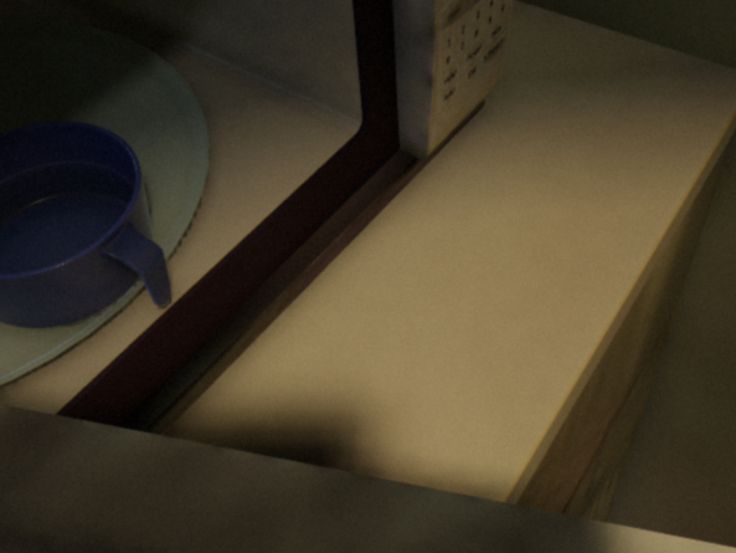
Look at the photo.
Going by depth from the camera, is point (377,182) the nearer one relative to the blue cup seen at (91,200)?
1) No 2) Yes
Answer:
1
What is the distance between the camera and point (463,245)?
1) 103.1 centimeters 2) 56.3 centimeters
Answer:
2
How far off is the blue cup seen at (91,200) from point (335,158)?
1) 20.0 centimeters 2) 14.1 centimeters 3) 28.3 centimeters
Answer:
2
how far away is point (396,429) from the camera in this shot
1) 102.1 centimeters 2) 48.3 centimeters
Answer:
2
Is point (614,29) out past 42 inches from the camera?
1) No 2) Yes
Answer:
1
